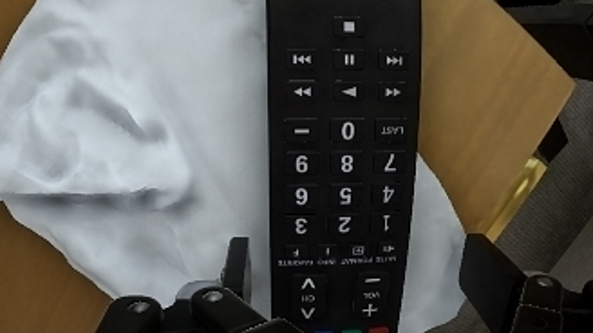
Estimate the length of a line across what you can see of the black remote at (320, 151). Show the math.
True span: about 4.9 cm
Edge pixels: (267, 151), (417, 151)
Span in the image = 417 - 267 = 150 px
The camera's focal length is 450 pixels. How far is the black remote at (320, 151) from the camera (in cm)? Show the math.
Distance = focal length * true span / span in the image = 450 * 4.9 / 150 = 14.7 cm
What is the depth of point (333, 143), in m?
0.142
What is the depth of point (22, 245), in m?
0.174
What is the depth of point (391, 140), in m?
0.141
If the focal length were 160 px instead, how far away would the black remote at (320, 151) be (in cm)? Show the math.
Distance = focal length * true span / span in the image = 160 * 4.9 / 150 = 5.2 cm
